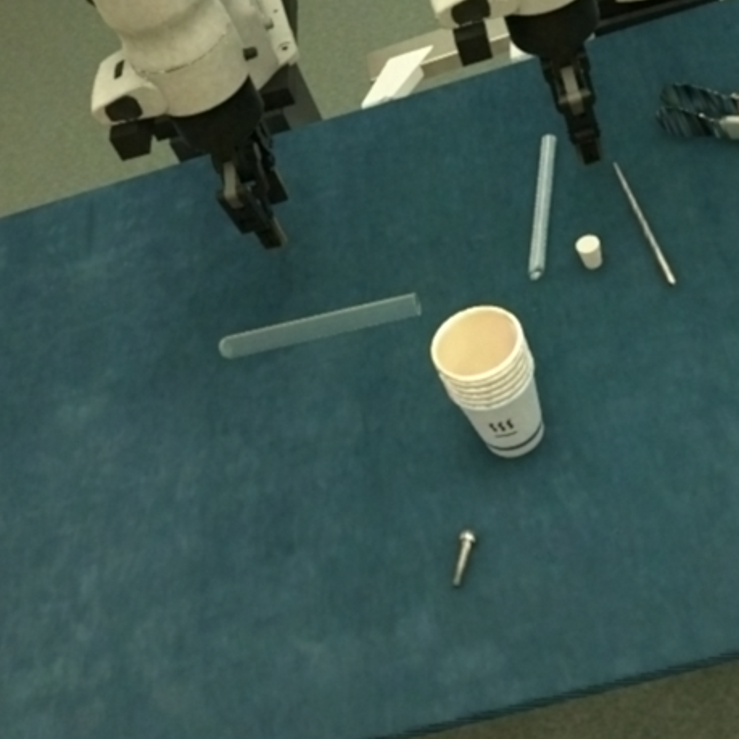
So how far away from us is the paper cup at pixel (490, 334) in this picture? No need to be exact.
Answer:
approx. 1.2 metres
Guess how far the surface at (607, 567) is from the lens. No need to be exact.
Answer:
approx. 1.1 metres
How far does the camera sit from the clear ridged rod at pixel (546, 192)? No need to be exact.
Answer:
approx. 1.4 metres
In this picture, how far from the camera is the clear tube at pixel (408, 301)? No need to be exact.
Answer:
approx. 1.4 metres
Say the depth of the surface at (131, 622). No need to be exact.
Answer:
approx. 1.3 metres
